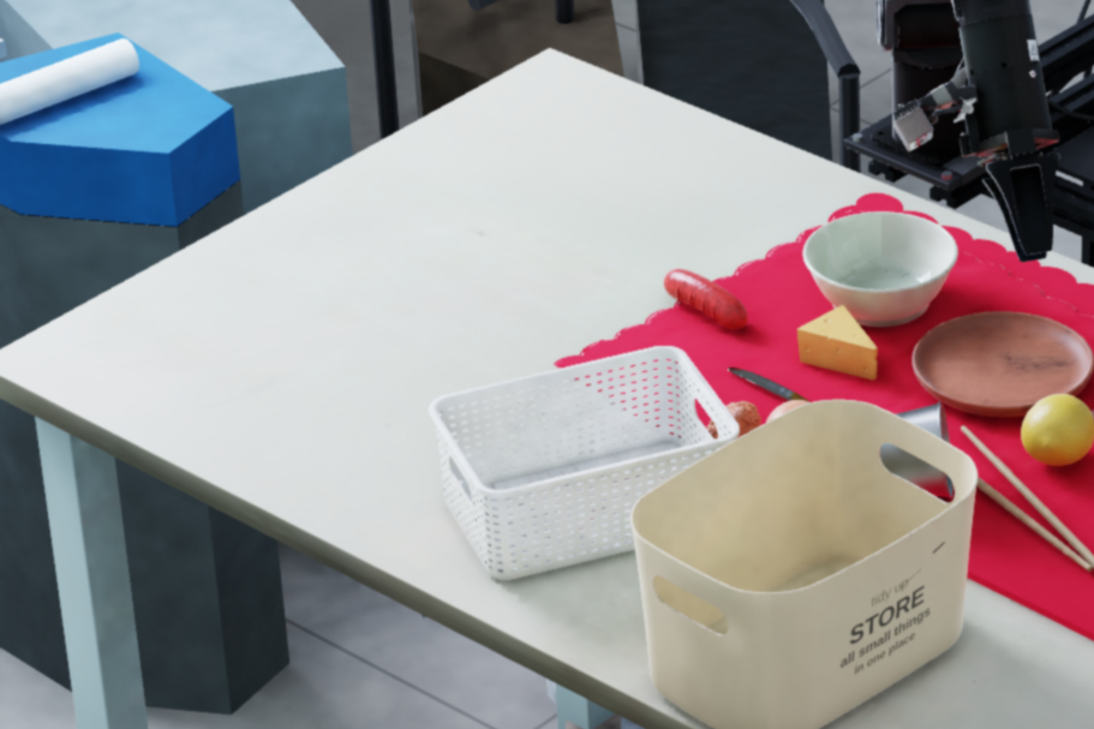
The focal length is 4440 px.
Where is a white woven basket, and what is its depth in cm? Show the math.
Pixel: (562, 531)
Opposite edges: (444, 495), (739, 426)
Size in pixels = √((739 - 444)² + (495 - 426)²) = 303 px
Actual size ≈ 23.9 cm
Depth = focal length · actual size / size in pixels = 4440 · 23.9 / 303 = 350.2 cm
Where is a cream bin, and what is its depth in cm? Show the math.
Pixel: (781, 625)
Opposite edges: (648, 661), (974, 465)
Size in pixels = √((974 - 648)² + (661 - 465)²) = 380 px
Actual size ≈ 28.3 cm
Depth = focal length · actual size / size in pixels = 4440 · 28.3 / 380 = 330.7 cm
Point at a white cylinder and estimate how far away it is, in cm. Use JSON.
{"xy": [72, 78], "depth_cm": 425.2}
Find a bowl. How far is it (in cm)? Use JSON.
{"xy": [882, 246], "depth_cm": 377.7}
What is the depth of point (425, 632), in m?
4.66
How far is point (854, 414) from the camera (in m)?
3.37
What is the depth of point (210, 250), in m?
3.85
